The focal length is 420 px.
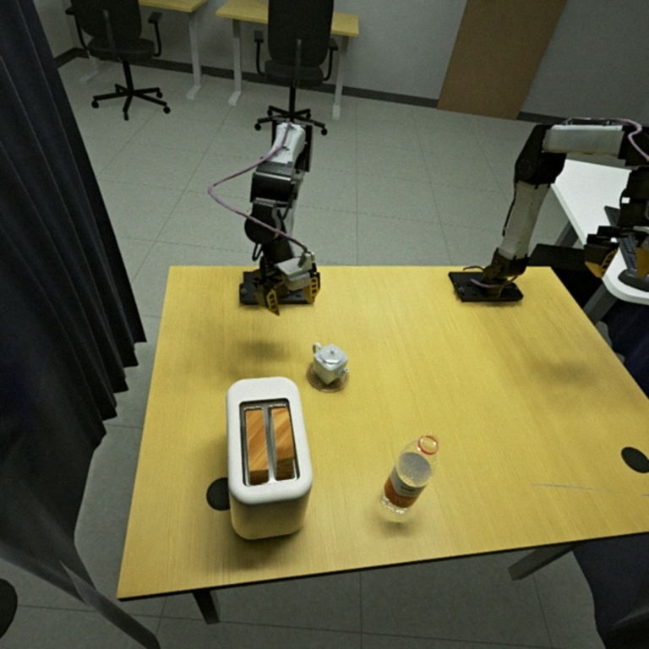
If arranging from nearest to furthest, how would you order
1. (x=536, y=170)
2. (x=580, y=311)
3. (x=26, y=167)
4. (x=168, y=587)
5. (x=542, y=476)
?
(x=168, y=587) < (x=542, y=476) < (x=536, y=170) < (x=26, y=167) < (x=580, y=311)

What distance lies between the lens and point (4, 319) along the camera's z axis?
943 mm

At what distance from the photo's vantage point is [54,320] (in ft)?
3.688

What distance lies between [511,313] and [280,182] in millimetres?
791

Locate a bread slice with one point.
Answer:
[255, 440]

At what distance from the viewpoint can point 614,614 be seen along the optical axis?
1.387 m

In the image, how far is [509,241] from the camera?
1101 mm

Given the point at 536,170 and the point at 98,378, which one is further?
the point at 98,378

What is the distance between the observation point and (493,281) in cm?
118.4

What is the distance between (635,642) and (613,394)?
794mm

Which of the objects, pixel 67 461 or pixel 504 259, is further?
pixel 67 461

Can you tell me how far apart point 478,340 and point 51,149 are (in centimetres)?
124.8

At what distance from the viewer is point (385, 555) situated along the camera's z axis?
0.727m

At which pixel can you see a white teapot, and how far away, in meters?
(334, 368), 0.911 meters

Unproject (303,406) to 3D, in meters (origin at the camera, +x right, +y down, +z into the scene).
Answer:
(-0.045, 0.178, 0.915)

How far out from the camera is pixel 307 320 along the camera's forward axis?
109.6cm

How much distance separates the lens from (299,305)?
1132 millimetres

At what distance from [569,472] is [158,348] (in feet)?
3.065

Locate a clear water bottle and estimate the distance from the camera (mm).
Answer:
(414,456), 654 mm

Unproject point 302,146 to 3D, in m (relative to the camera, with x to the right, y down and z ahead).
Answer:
(-0.048, -0.398, 0.944)

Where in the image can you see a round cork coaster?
[323, 386]
